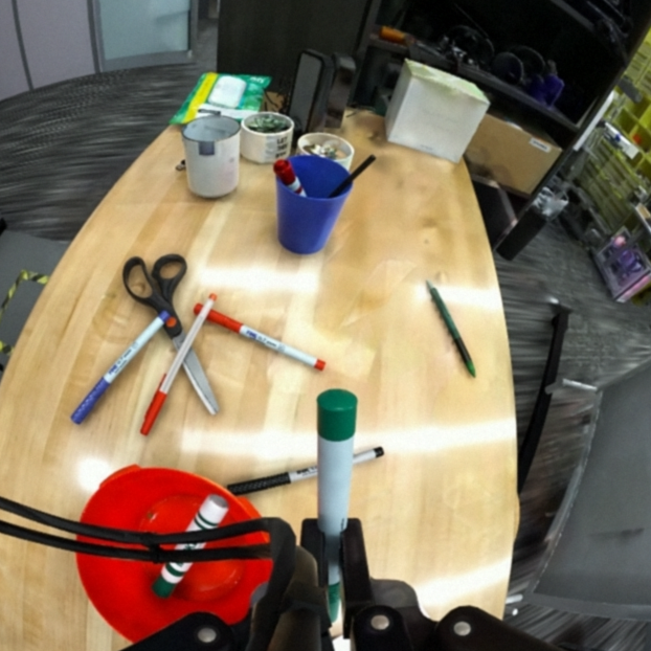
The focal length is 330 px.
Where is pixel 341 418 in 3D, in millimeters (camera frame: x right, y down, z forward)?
(4, 20, 69)

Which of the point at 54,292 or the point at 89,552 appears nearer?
the point at 89,552

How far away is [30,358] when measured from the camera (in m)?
0.25

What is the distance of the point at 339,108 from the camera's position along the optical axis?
504 mm

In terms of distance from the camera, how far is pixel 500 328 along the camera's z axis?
0.39m

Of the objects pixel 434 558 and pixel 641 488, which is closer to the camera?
pixel 434 558

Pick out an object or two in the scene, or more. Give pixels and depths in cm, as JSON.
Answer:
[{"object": "marker", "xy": [341, 417], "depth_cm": 6.9}, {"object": "white pot", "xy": [263, 129], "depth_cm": 42.5}, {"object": "white box", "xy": [445, 117], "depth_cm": 49.5}, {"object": "white mug", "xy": [205, 173], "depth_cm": 35.1}, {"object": "scissors", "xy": [170, 288], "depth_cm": 30.9}]

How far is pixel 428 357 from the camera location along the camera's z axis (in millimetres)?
346

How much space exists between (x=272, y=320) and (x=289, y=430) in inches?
4.45

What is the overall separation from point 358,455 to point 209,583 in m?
0.18

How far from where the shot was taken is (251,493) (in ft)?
0.81

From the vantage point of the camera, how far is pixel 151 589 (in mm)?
176

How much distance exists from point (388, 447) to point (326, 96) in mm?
465

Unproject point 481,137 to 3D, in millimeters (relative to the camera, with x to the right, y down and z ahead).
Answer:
(556, -666, 930)

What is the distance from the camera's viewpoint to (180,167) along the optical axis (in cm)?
41.1

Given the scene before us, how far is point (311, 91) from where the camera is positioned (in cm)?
38.8

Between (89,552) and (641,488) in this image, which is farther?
(641,488)

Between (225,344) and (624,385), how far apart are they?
1840mm
